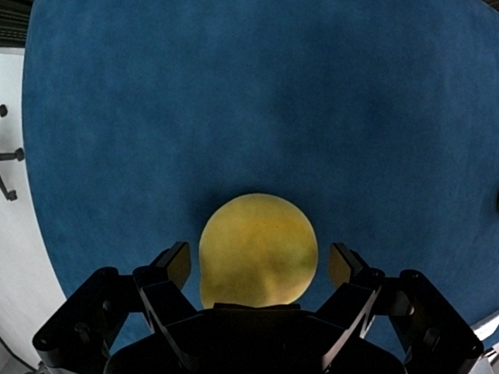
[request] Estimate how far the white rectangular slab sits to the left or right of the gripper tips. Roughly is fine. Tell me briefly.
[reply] Estimate: 0.39 m right.
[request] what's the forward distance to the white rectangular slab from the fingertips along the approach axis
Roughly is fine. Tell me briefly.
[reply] 0.05 m forward.
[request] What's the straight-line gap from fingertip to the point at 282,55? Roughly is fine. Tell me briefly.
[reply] 0.13 m from the fingertips.
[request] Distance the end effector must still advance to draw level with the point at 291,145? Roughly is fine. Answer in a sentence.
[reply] The point at 291,145 is 0.03 m ahead.
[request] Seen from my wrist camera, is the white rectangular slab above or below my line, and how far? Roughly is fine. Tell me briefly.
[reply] 0.20 m down relative to the gripper axis.
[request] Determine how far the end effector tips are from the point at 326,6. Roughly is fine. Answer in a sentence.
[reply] The fingertips are 0.17 m from the point at 326,6.
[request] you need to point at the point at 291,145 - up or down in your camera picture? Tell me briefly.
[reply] Up.
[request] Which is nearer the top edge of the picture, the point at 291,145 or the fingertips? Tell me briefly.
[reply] The point at 291,145 is nearer the top of the picture than the fingertips.
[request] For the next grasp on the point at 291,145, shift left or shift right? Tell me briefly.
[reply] Confirmed: right.
